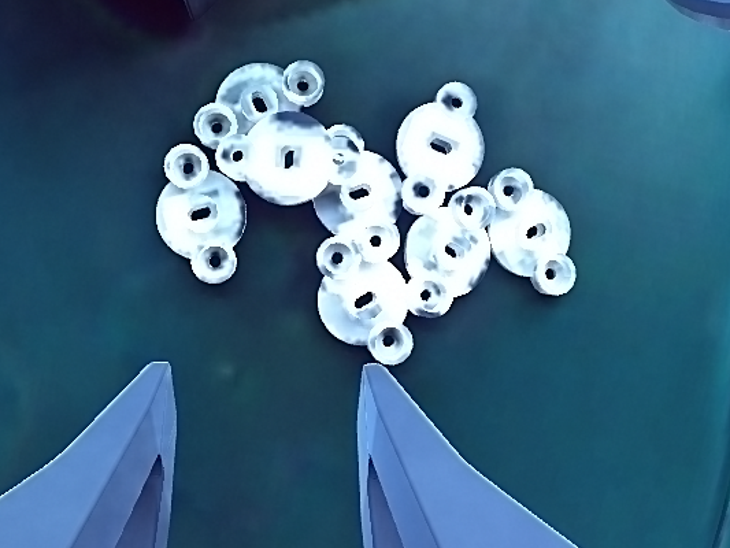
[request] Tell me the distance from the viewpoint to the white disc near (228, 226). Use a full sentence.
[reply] The distance from the camera to the white disc near (228, 226) is 14.0 centimetres.
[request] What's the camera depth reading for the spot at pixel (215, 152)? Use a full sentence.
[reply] From the look of it, the spot at pixel (215, 152) is 14.2 centimetres from the camera.
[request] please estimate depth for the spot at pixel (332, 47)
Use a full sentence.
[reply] Looking through the camera, the spot at pixel (332, 47) is about 14.5 centimetres away.
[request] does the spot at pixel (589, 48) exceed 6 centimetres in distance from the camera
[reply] yes
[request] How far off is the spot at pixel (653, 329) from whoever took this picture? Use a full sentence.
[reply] The distance from the camera to the spot at pixel (653, 329) comes out to 15.4 centimetres.
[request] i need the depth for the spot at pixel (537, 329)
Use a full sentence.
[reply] The distance between the lens and the spot at pixel (537, 329) is 15.1 centimetres.
